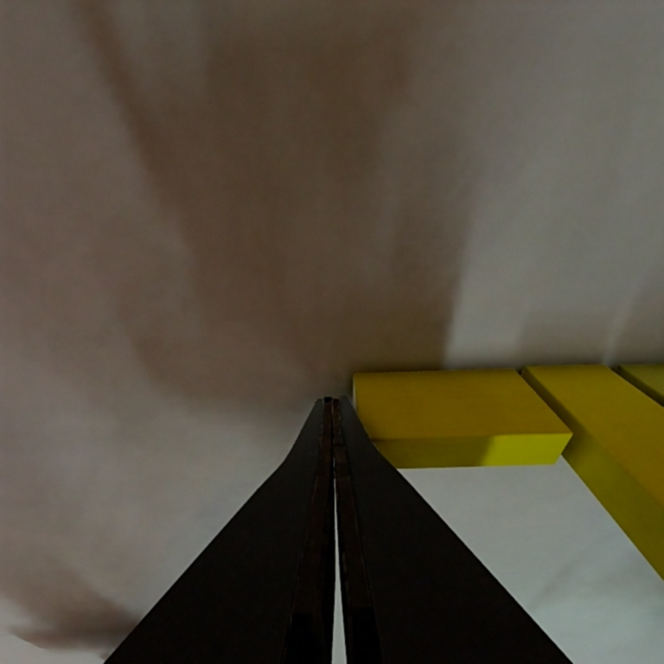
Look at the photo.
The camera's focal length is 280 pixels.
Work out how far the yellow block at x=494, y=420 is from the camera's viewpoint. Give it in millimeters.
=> 81
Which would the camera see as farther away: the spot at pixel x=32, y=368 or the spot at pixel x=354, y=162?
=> spot at pixel x=32, y=368
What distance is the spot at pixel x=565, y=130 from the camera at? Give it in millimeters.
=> 66
